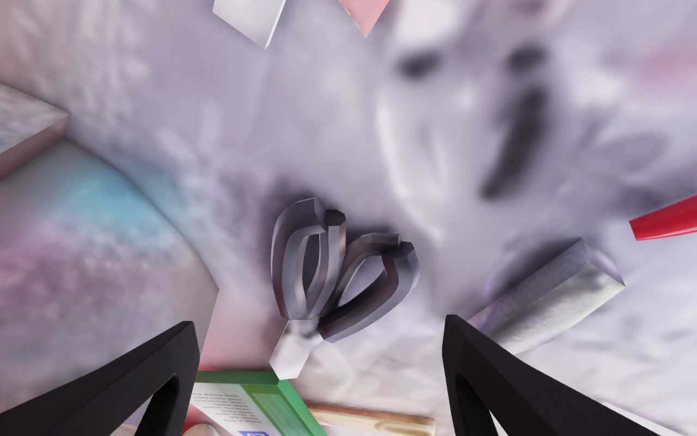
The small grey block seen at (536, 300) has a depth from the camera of 6.3 inches.
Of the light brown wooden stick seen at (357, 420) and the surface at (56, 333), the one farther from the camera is the light brown wooden stick seen at (357, 420).
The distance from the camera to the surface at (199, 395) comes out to 10.7 inches.
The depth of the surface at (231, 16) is 4.3 inches.
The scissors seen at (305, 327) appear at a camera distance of 7.9 inches.
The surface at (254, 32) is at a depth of 4.3 inches.
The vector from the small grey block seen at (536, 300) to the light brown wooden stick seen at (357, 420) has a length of 6.1 inches.
